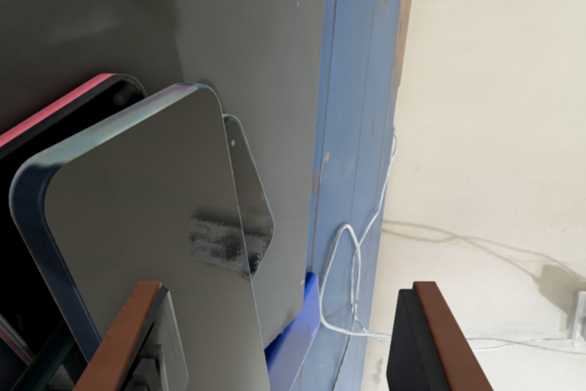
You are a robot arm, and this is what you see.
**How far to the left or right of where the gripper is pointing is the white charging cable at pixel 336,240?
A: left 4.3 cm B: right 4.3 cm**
B

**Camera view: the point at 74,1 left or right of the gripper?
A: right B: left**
B

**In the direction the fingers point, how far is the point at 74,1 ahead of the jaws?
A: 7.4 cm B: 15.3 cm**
A

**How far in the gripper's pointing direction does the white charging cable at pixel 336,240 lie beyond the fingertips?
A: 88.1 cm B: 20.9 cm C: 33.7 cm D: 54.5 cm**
C

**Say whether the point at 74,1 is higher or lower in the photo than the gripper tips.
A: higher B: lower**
A

